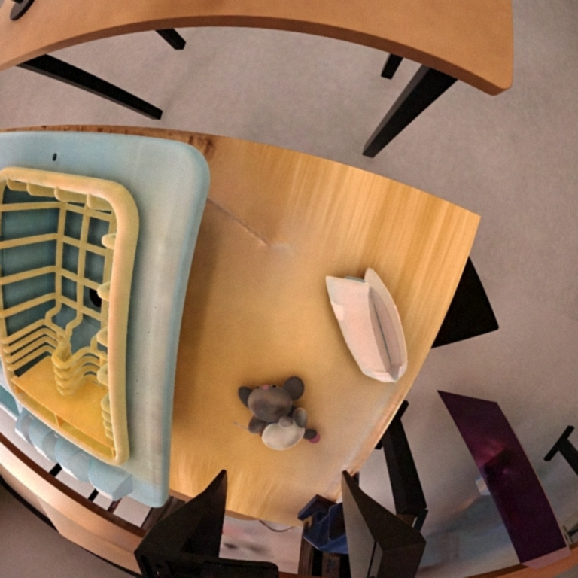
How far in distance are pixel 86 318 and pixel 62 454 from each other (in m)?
0.114

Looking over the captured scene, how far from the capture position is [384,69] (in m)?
0.663

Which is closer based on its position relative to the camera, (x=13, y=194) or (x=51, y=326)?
(x=13, y=194)

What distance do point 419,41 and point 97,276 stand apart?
318 millimetres

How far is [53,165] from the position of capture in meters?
0.108

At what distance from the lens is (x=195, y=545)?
0.300 feet

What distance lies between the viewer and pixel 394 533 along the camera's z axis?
0.090 m

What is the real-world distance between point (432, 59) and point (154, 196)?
24.4 cm

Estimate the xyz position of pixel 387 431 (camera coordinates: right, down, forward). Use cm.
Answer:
(36.0, 51.9, 93.1)

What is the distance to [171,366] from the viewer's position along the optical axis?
136 millimetres

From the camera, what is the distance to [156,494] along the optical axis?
0.168 metres

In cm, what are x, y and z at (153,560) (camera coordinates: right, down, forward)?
(-5.6, 11.2, 7.3)

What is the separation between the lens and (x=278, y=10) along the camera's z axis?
6.55 inches

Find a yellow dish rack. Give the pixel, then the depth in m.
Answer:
[103, 436], 0.149 m

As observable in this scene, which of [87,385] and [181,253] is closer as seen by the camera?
[181,253]

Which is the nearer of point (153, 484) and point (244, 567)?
point (244, 567)

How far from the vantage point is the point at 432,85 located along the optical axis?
0.271m

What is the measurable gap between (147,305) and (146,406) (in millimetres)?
62
